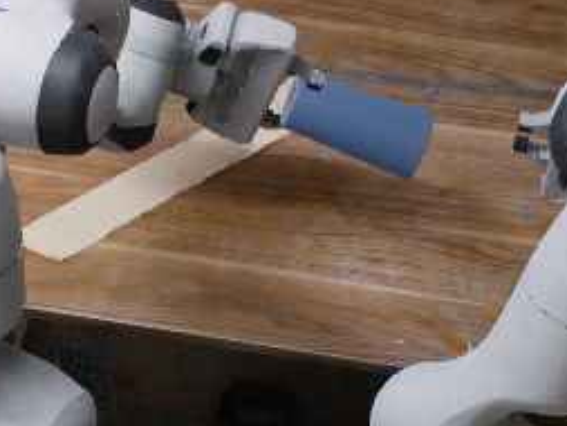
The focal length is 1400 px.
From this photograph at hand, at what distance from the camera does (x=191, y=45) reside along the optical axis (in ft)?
5.342

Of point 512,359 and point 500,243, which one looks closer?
point 512,359

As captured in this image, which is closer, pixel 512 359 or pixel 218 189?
pixel 512 359

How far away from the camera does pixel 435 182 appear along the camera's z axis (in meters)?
1.904

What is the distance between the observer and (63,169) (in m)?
1.941

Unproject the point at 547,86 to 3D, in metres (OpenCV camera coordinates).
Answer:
(0.377, -0.181, 2.002)

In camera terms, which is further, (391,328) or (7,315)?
(391,328)

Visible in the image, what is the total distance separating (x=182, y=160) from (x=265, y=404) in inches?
33.33

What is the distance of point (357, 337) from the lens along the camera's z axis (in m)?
1.760

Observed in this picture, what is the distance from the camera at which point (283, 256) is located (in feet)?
6.033

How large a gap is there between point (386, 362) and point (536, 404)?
56.8 centimetres

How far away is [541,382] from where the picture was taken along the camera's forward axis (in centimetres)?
116.5

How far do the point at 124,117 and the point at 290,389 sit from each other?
1291 mm

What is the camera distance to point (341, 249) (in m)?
1.842

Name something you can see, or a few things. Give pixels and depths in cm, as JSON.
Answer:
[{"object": "blue cup", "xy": [346, 113], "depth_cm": 165.8}, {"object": "beige cloth strip", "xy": [61, 227], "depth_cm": 187.9}]

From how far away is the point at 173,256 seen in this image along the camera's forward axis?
184.5cm

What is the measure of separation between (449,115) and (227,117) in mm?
396

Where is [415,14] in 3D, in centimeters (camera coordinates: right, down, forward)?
(19.7, -29.6, 209.7)
